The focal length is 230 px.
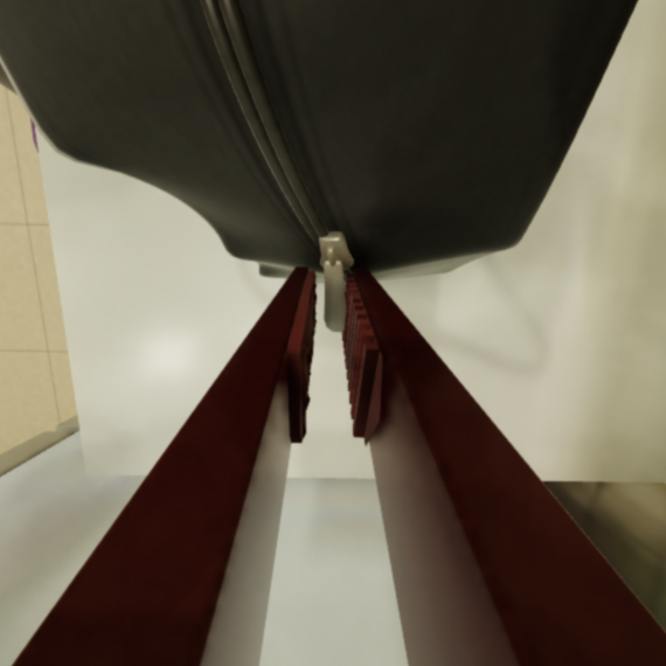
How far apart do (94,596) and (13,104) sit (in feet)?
6.24

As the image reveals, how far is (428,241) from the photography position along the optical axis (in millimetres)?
62

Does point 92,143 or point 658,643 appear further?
point 92,143

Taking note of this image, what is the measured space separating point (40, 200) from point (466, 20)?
173.7cm

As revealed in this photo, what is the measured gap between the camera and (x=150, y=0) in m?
0.03

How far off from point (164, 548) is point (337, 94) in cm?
5.3

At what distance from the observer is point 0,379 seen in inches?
43.60

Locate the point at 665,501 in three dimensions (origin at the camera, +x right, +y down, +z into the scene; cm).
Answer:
(37.5, 18.9, 28.9)

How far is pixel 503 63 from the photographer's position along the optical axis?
2.9 centimetres

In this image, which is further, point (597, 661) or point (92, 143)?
point (92, 143)

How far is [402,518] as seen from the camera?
2.7cm

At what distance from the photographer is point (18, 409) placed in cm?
114.1

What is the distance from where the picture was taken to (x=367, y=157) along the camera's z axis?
0.04 metres

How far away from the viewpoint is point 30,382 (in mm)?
1118

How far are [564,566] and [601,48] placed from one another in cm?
5.3

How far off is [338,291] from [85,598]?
0.06m

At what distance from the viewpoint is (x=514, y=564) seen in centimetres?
1.4

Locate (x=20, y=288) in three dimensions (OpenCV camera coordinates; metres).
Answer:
(-1.498, -0.221, 1.031)

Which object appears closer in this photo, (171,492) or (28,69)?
(171,492)

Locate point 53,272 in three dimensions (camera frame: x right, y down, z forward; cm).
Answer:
(-132.9, -29.1, 102.5)

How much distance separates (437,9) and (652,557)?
545mm
